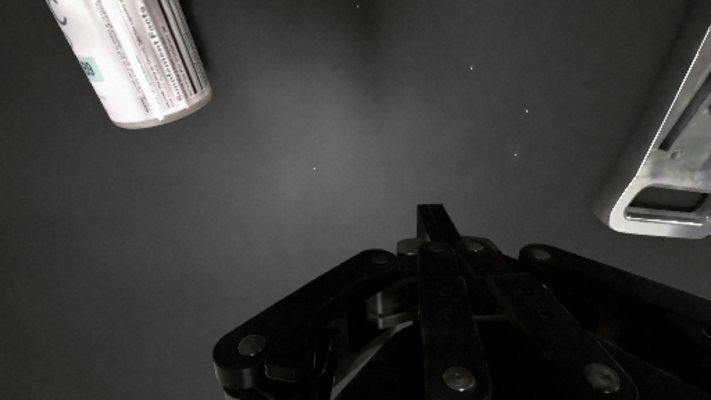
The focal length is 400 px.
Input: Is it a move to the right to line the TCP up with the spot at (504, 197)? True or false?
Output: true
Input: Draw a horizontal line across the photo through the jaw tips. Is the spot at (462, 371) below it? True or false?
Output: true
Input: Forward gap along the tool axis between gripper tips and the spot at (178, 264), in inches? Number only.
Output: 3.9
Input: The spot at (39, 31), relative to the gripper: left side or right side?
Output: left
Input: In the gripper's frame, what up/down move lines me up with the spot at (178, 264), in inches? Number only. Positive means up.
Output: -3.1
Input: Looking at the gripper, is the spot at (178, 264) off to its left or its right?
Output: left
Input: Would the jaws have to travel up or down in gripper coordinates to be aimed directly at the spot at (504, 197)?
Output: down
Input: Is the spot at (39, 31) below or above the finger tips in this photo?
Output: above
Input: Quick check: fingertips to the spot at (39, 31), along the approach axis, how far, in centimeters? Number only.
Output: 6.3
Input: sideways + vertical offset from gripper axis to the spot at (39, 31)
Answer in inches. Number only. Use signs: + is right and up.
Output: (-7.4, 3.0)
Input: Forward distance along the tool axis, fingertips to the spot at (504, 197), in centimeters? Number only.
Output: 13.8
